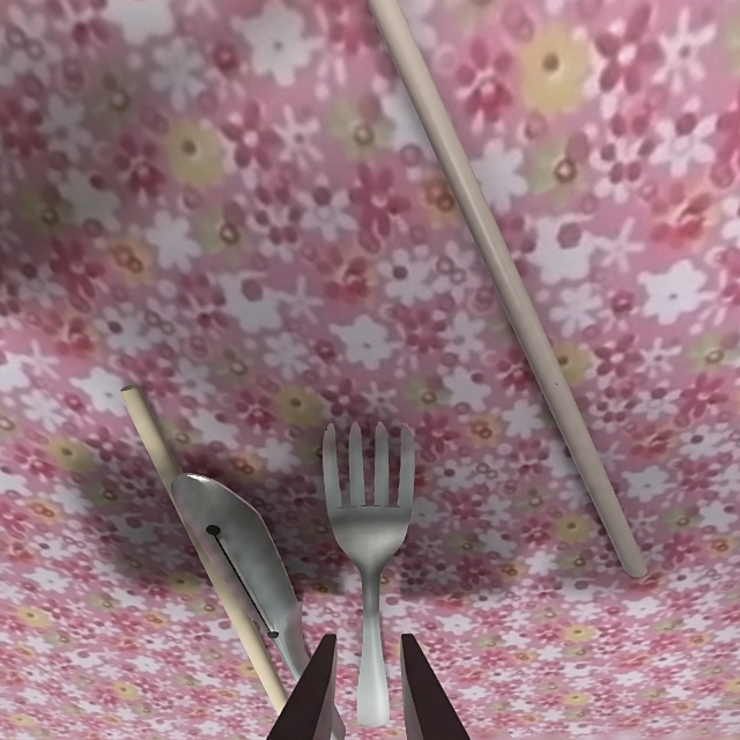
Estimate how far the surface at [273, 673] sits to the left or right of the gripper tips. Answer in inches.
1.6 inches left
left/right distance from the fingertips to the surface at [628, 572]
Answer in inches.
3.5 inches right
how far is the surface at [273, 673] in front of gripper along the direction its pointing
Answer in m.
0.027 metres
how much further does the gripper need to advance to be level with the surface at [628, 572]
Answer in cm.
0.7 centimetres
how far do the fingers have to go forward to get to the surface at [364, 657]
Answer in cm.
1.4 centimetres
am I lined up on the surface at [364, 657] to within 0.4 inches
no
